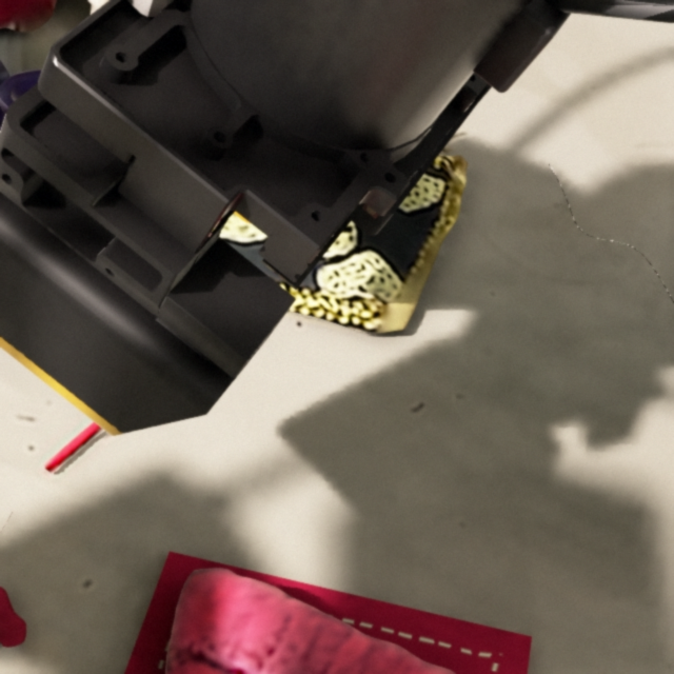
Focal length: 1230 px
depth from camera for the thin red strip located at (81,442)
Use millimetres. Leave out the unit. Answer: 384
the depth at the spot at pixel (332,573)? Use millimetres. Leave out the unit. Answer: 362
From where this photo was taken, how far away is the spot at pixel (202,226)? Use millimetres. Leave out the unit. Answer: 224
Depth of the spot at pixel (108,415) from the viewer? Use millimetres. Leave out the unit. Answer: 264
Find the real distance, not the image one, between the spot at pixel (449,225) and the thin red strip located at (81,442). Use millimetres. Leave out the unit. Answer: 160
